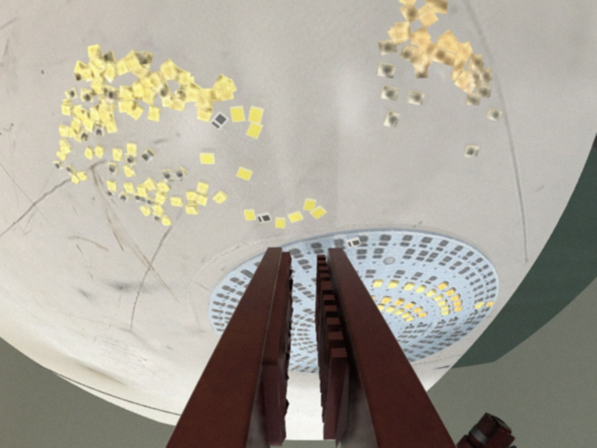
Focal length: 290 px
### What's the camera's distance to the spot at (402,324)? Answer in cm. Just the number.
12.4

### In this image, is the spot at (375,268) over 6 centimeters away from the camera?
yes

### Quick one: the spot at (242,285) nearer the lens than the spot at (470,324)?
yes

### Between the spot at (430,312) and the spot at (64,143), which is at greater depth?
spot at (430,312)

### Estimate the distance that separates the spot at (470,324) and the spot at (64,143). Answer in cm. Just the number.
18.8

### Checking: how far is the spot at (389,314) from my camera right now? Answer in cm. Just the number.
11.6

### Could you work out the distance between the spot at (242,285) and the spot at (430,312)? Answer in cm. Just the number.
8.2

